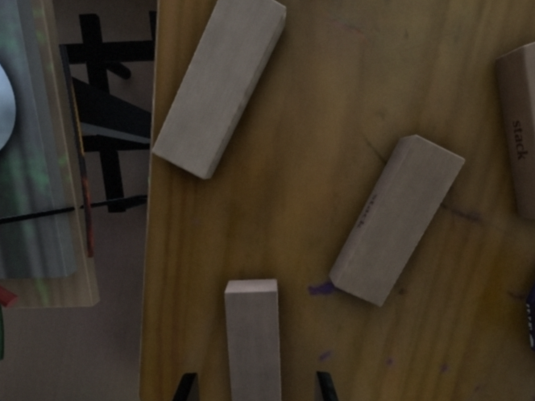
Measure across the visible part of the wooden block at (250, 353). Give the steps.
True size ≈ 2.5 cm
Edges: (228, 354), (279, 352)
Apparent size = √((279 − 228)² + (354 − 352)²) = 51 px
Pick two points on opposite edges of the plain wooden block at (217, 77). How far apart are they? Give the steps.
True size ≈ 2.7 cm
Edges: (189, 64), (251, 94)
Apparent size = √((251 − 189)² + (94 − 64)²) = 69 px
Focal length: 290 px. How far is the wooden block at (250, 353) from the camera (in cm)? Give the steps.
Depth = focal length × true size / apparent size = 290 × 2.5 / 51 = 14.2 cm
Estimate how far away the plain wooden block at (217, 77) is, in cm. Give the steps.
Depth = focal length × true size / apparent size = 290 × 2.7 / 69 = 11.3 cm
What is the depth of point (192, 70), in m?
0.115
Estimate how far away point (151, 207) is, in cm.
14.1
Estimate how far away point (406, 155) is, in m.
0.122
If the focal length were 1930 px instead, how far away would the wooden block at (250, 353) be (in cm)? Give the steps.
Depth = focal length × true size / apparent size = 1930 × 2.5 / 51 = 94.6 cm
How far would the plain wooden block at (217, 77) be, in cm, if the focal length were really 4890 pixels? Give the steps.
Depth = focal length × true size / apparent size = 4890 × 2.7 / 69 = 191.3 cm
